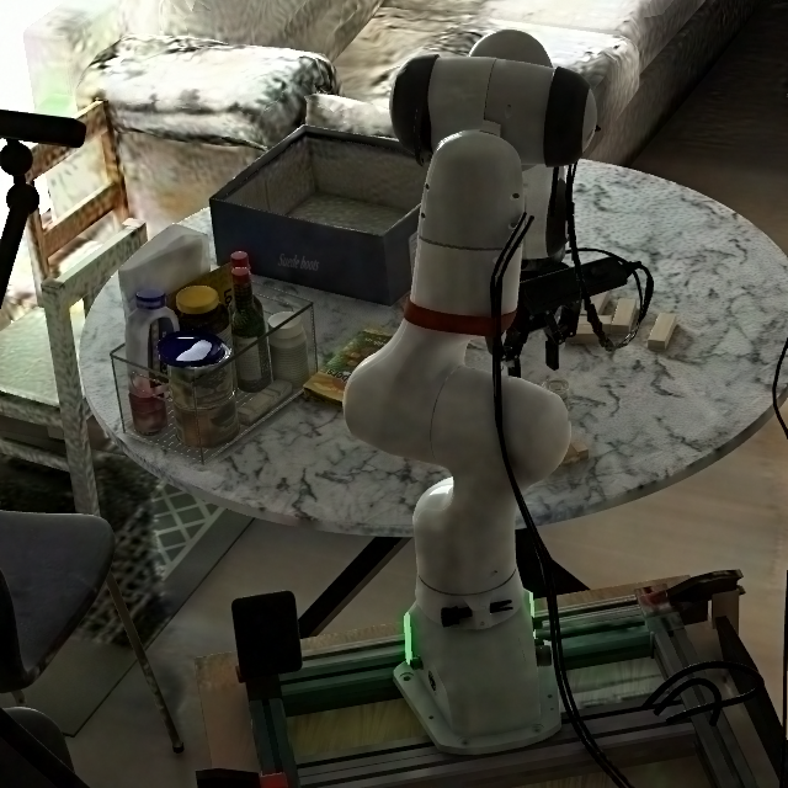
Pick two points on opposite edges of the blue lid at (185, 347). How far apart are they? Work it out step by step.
True size ≈ 8.7 cm
Endpoints: (156, 350), (222, 345)
Size in pixels = √((222 − 156)² + (350 − 345)²) = 66 px
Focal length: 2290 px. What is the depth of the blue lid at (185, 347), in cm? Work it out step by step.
Depth = focal length × true size / size in pixels = 2290 × 8.7 / 66 = 301.9 cm
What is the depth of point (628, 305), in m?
3.252
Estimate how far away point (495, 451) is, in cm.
235.8
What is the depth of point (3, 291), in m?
2.482
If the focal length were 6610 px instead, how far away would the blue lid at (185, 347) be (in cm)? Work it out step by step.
Depth = focal length × true size / size in pixels = 6610 × 8.7 / 66 = 871.3 cm
